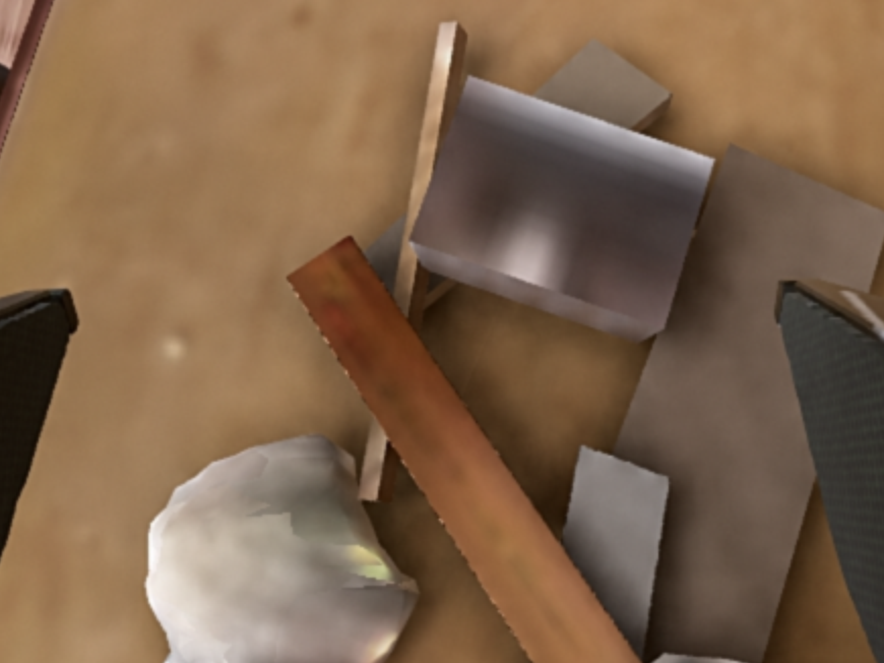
**What is the lateral distance, with direction, from the gripper tips to the grey block at pixel 517,194 in inches?**
right: 0.4

**The grey block at pixel 517,194: still ahead of the fingertips after they advance 1 in in the direction they face?**
yes

**how far till the fingertips are even with the point at 299,116
I need it in inches. Number only.**
5.0

**Would the gripper have to move left or right to meet the point at 299,116?**
left

